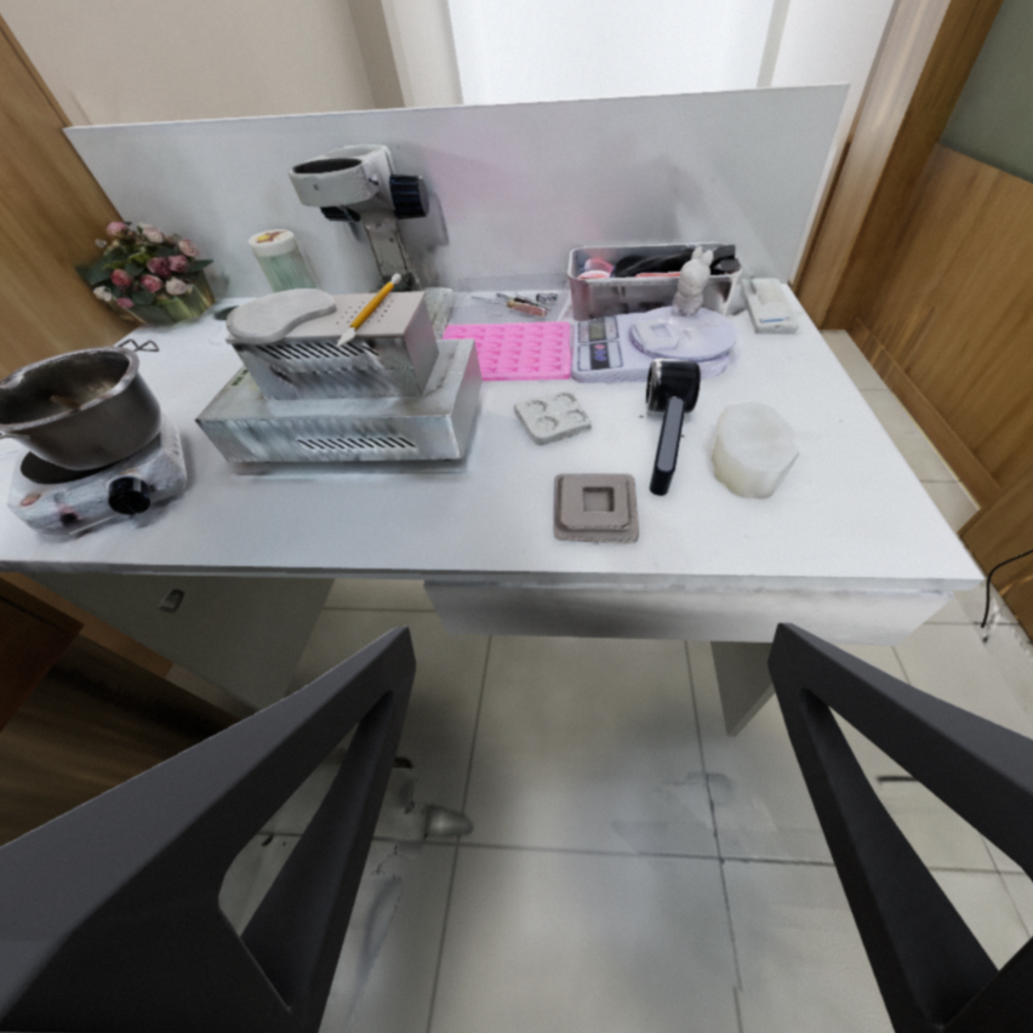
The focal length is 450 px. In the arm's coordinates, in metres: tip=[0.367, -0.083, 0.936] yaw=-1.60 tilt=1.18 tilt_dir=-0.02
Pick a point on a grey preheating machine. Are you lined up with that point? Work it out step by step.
Grey preheating machine: pixel (415, 374)
Where the gripper would land if lowered straight down: (586, 869)
Offset right in the picture ~ -0.154 m
Offset up in the picture ~ 0.330 m
Picture right, in the arm's axes = (cos(yaw), sin(yaw)) = (cos(-1.60), sin(-1.60)) = (-0.029, -1.000)
Picture up, in the arm's axes = (-sin(yaw), cos(yaw)) = (1.000, -0.029)
Move = offset right * picture right + offset up * picture up = -0.154 * (-0.029, -1.000) + 0.330 * (1.000, -0.029) = (0.334, 0.144) m
Target = tip + move = (0.367, -0.083) + (0.334, 0.144) = (0.701, 0.061) m
Length of the move = sqrt(0.334**2 + 0.144**2) = 0.364 m
Lined up (within 0.02 m)? 0.364 >= 0.02, so no
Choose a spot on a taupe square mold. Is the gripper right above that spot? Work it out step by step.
Taupe square mold: pixel (603, 506)
Where the gripper would land if lowered straight down: (586, 869)
Offset right in the picture ~ 0.023 m
Offset up in the picture ~ 0.237 m
Picture right, in the arm's axes = (cos(yaw), sin(yaw)) = (cos(-1.60), sin(-1.60)) = (-0.029, -1.000)
Picture up, in the arm's axes = (-sin(yaw), cos(yaw)) = (1.000, -0.029)
Move = offset right * picture right + offset up * picture up = 0.023 * (-0.029, -1.000) + 0.237 * (1.000, -0.029) = (0.236, -0.030) m
Target = tip + move = (0.367, -0.083) + (0.236, -0.030) = (0.603, -0.113) m
Length of the move = sqrt(0.236**2 + (-0.030)**2) = 0.238 m
Lined up (within 0.02 m)? 0.238 >= 0.02, so no
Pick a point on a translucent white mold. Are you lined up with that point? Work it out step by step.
Translucent white mold: pixel (754, 472)
Where the gripper would land if lowered straight down: (586, 869)
Offset right in the picture ~ 0.163 m
Offset up in the picture ~ 0.253 m
Picture right, in the arm's axes = (cos(yaw), sin(yaw)) = (cos(-1.60), sin(-1.60)) = (-0.029, -1.000)
Picture up, in the arm's axes = (-sin(yaw), cos(yaw)) = (1.000, -0.029)
Move = offset right * picture right + offset up * picture up = 0.163 * (-0.029, -1.000) + 0.253 * (1.000, -0.029) = (0.248, -0.170) m
Target = tip + move = (0.367, -0.083) + (0.248, -0.170) = (0.615, -0.253) m
Length of the move = sqrt(0.248**2 + (-0.170)**2) = 0.301 m
Lined up (within 0.02 m)? 0.301 >= 0.02, so no
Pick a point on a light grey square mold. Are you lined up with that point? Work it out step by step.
Light grey square mold: pixel (537, 420)
Where the gripper would land if lowered straight down: (586, 869)
Offset right in the picture ~ -0.045 m
Offset up in the picture ~ 0.370 m
Picture right, in the arm's axes = (cos(yaw), sin(yaw)) = (cos(-1.60), sin(-1.60)) = (-0.029, -1.000)
Picture up, in the arm's axes = (-sin(yaw), cos(yaw)) = (1.000, -0.029)
Move = offset right * picture right + offset up * picture up = -0.045 * (-0.029, -1.000) + 0.370 * (1.000, -0.029) = (0.371, 0.034) m
Target = tip + move = (0.367, -0.083) + (0.371, 0.034) = (0.738, -0.049) m
Length of the move = sqrt(0.371**2 + 0.034**2) = 0.373 m
Lined up (within 0.02 m)? 0.373 >= 0.02, so no
